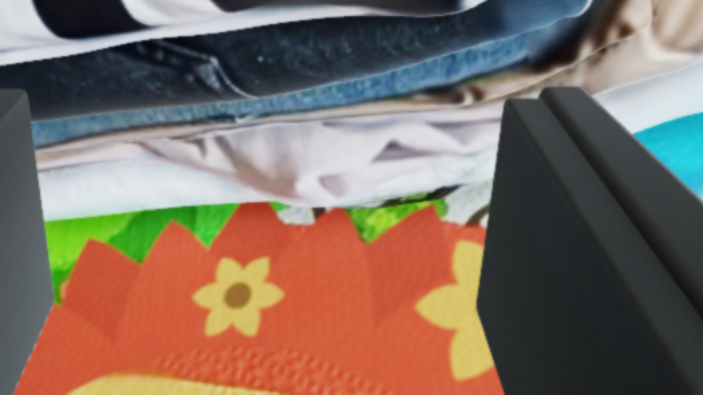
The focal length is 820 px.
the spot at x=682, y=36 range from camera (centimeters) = 23.4
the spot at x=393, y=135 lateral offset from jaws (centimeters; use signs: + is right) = 3.4
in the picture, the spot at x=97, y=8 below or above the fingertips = above
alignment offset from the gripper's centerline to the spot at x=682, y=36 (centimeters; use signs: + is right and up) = [11.3, -3.5]
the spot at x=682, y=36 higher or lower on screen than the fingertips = higher
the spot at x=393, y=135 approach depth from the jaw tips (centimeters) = 18.0
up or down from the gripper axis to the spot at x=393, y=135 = down
